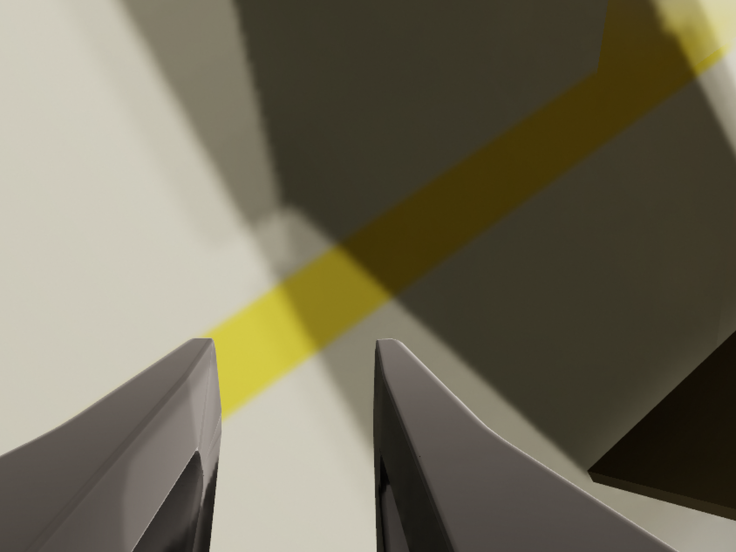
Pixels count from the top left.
1. Pixel (397,452) is how far from the camera? Round it. Tell me briefly.
Around 7 centimetres.
2. is pixel (404,381) further away than 10 centimetres from cam
no
3. Give me the depth of pixel (142,526). Round it. Tell me briefly.
Somewhere near 7 centimetres.
